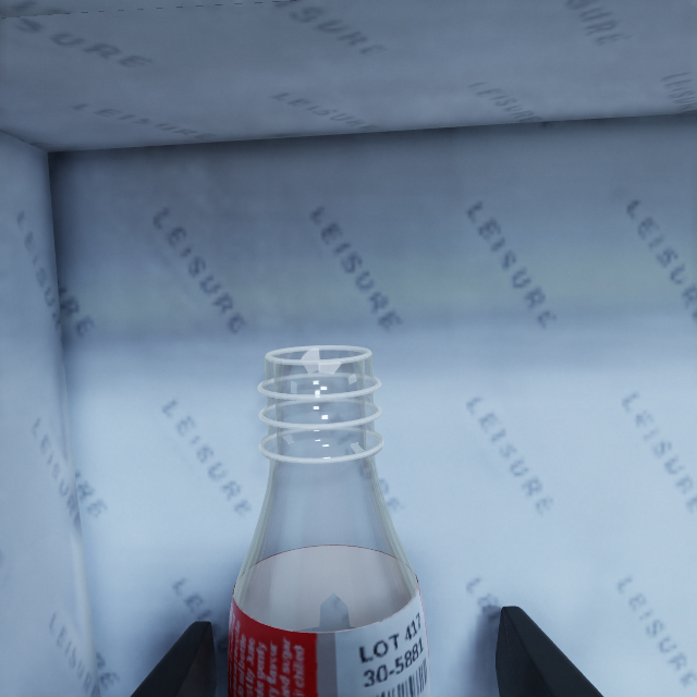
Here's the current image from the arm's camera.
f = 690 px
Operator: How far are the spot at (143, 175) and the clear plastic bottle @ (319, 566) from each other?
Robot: That's roughly 72 mm.
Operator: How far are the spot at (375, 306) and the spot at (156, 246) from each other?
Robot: That's roughly 40 mm.
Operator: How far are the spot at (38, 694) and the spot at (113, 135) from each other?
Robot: That's roughly 90 mm.
